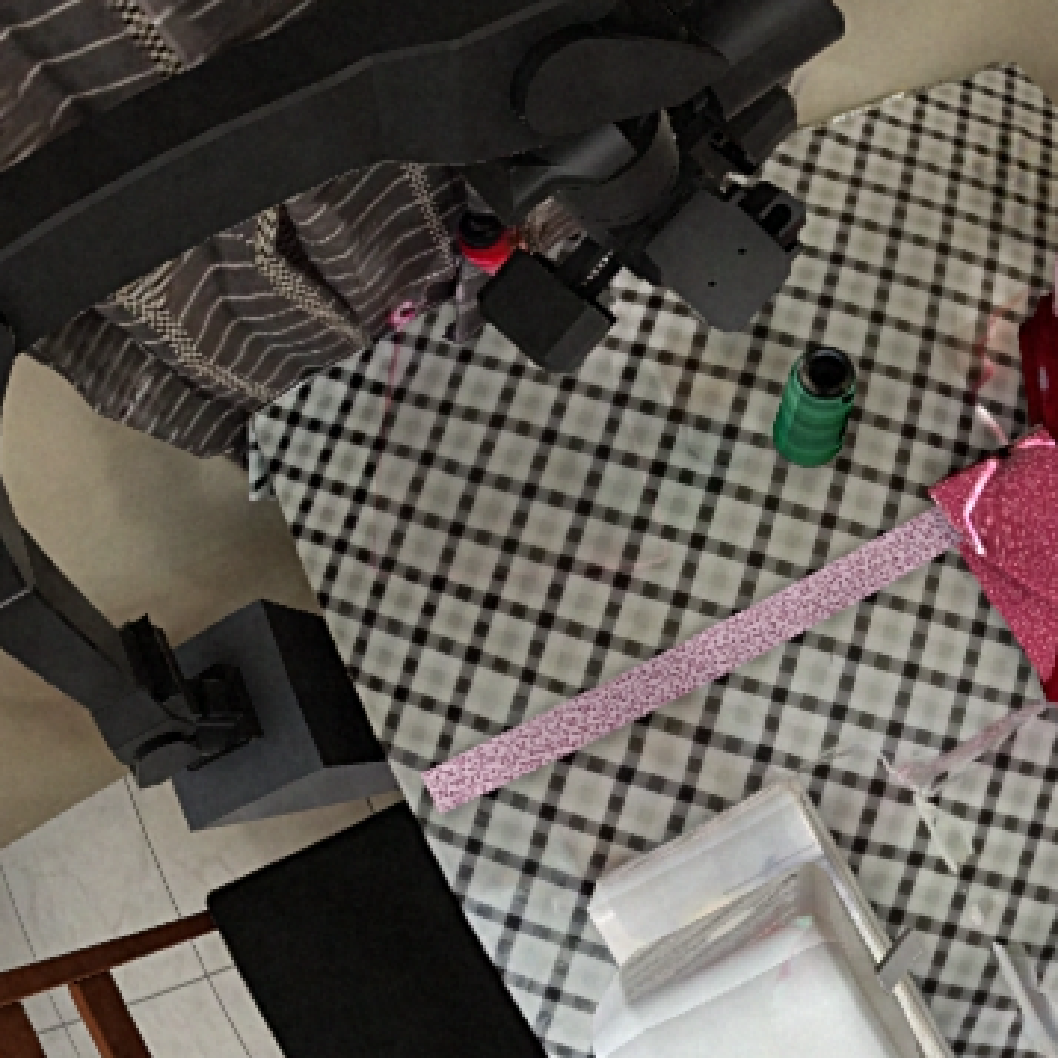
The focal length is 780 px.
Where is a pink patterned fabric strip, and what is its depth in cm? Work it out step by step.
Position in the image: (594, 712)
Edge pixels: (432, 797), (954, 525)
Apparent span = sqrt((954 - 432)^2 + (797 - 525)^2) = 589 px
Actual span ≈ 40.8 cm
Distance from the camera = focal length * actual span / apparent span = 780 * 40.8 / 589 = 54.0 cm
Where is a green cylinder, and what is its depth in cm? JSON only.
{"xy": [825, 371], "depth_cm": 46.1}
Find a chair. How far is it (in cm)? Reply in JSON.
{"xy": [398, 1041], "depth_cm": 76.6}
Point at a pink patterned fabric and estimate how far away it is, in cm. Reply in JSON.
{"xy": [1003, 508], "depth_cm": 50.7}
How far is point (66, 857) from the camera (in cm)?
125.5
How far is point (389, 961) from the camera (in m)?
0.79
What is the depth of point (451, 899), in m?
0.81
